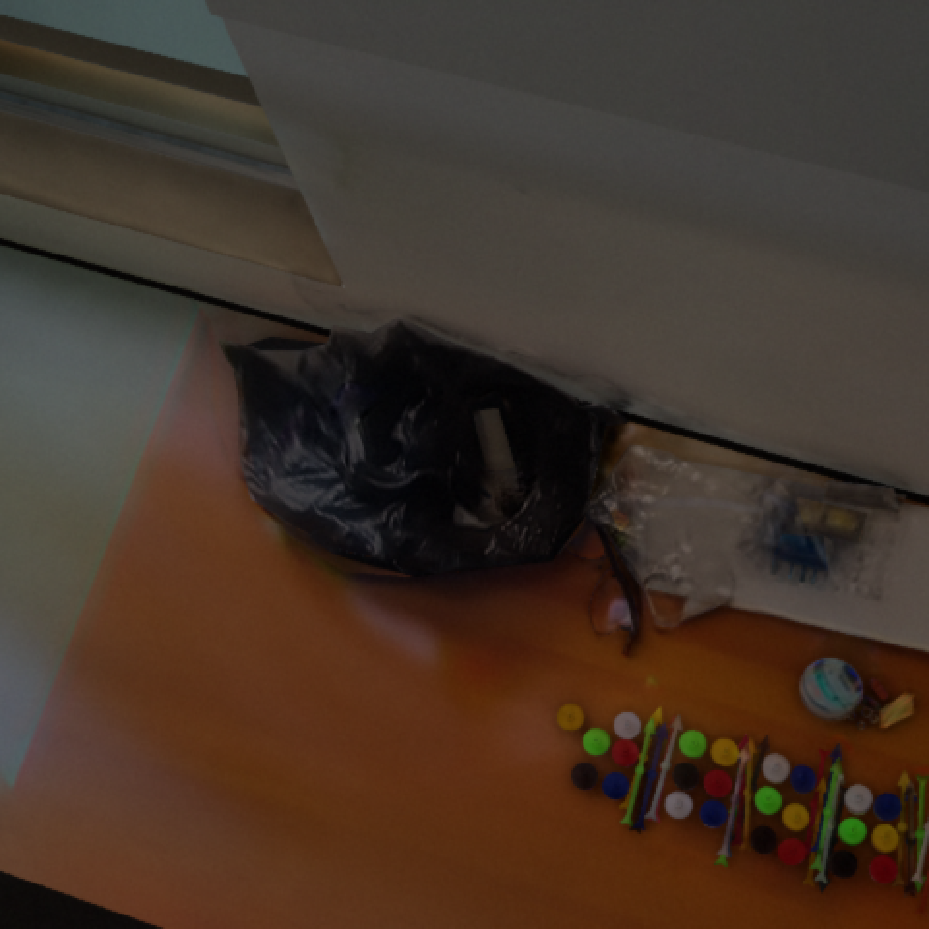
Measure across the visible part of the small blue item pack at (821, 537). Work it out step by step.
Actual size: about 10.2 cm
Endpoints: (811, 589), (833, 480)
Size in the image = sqrt((833 - 811)^2 + (589 - 480)^2) = 111 px
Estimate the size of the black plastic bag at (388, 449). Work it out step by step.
Actual size: about 37.1 cm
Endpoints: (240, 466), (626, 423)
Size in the image = sqrt((626 - 240)^2 + (466 - 423)^2) = 388 px
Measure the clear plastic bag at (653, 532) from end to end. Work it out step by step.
Actual size: about 15.4 cm
Endpoints: (592, 498), (735, 578)
Size in the image = sqrt((735 - 592)^2 + (578 - 498)^2) = 164 px
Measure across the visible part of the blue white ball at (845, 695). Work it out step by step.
Actual size: about 9.4 cm
Endpoints: (801, 675), (897, 720)
Size in the image = sqrt((897 - 801)^2 + (720 - 675)^2) = 106 px
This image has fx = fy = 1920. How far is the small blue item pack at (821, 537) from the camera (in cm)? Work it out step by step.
Distance = focal length * actual size / size in the image = 1920 * 10.2 / 111 = 176.4 cm
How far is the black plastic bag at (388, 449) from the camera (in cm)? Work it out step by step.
Distance = focal length * actual size / size in the image = 1920 * 37.1 / 388 = 183.6 cm
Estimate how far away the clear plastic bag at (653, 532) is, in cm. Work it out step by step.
Distance = focal length * actual size / size in the image = 1920 * 15.4 / 164 = 180.3 cm
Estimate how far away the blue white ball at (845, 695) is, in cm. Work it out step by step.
Distance = focal length * actual size / size in the image = 1920 * 9.4 / 106 = 170.3 cm
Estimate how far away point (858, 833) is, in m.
1.689
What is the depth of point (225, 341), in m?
1.873
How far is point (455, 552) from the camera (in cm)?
175.4
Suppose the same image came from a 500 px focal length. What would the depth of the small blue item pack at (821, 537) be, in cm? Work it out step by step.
Distance = focal length * actual size / size in the image = 500 * 10.2 / 111 = 45.9 cm
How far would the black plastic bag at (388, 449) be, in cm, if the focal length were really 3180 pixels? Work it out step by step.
Distance = focal length * actual size / size in the image = 3180 * 37.1 / 388 = 304.1 cm
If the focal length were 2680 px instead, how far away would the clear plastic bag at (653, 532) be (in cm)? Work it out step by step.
Distance = focal length * actual size / size in the image = 2680 * 15.4 / 164 = 251.7 cm
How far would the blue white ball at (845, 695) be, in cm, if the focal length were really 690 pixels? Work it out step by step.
Distance = focal length * actual size / size in the image = 690 * 9.4 / 106 = 61.2 cm
